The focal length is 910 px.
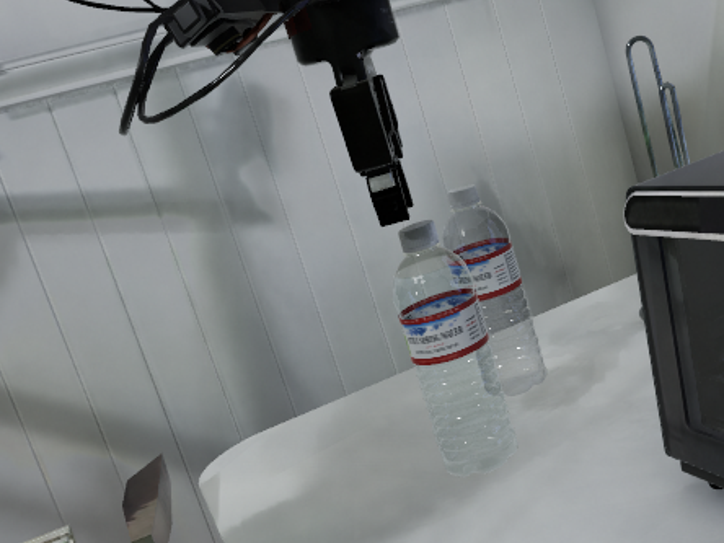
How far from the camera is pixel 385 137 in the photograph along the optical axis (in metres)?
0.62

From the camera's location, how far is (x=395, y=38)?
2.139ft

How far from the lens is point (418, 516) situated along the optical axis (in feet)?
2.23

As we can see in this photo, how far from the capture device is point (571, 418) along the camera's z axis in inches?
29.55

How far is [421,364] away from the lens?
0.69 m

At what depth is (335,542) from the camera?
687 millimetres

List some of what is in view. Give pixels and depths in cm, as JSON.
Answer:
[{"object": "water bottle", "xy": [459, 372], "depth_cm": 68.4}, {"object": "grey metal wire holder", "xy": [662, 97], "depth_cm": 78.9}]

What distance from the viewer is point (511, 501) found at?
25.61 inches

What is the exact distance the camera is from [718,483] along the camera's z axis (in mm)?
537
